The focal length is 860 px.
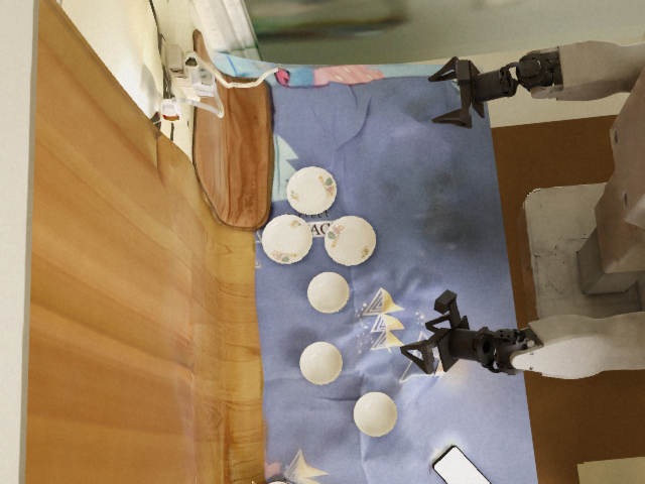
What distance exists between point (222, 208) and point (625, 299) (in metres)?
1.14

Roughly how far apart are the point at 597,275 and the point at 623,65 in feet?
2.16

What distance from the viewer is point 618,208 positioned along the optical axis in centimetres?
181.0

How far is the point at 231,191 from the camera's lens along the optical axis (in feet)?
6.39

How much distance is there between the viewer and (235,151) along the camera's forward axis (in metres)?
1.98

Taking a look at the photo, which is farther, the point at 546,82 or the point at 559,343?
the point at 546,82

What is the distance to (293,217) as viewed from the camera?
6.316 ft

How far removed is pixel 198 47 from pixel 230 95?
0.22 m

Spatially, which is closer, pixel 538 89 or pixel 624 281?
pixel 538 89

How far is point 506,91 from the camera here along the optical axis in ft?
5.60

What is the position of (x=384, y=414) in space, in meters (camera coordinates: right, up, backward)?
(0.130, -0.362, -1.799)

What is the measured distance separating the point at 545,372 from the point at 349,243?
22.06 inches

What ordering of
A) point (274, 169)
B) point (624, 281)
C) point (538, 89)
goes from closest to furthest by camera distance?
point (538, 89)
point (274, 169)
point (624, 281)

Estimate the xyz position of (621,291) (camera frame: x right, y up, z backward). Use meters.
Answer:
(0.807, -0.135, -2.319)

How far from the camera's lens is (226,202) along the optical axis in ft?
6.29

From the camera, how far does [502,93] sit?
171.1cm

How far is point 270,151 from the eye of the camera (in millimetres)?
1987
